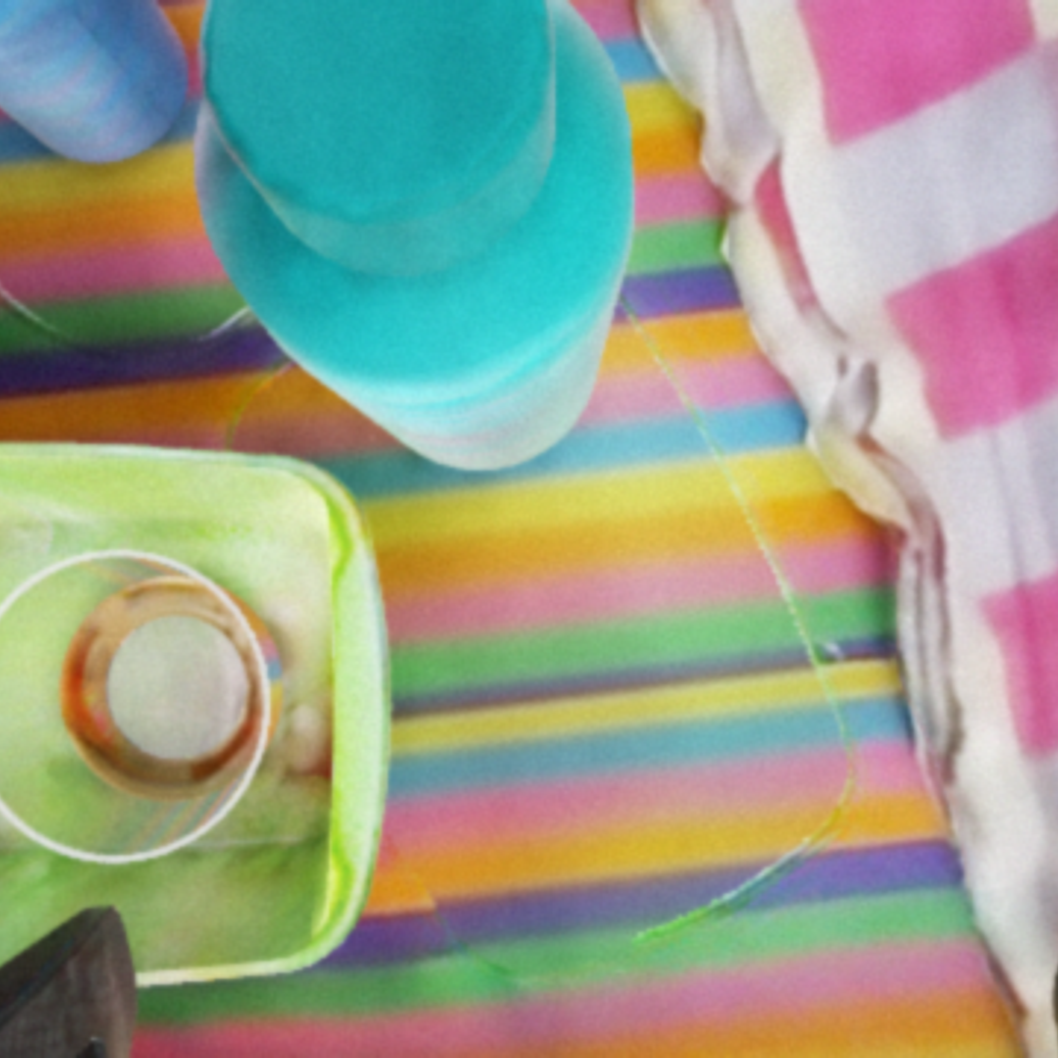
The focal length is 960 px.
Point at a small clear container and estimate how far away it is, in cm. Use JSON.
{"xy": [130, 656], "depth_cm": 39.3}
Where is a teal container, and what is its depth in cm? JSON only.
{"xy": [489, 339], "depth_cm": 19.6}
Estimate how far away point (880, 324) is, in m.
0.38
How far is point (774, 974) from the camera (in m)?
0.39
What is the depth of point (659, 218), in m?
0.40
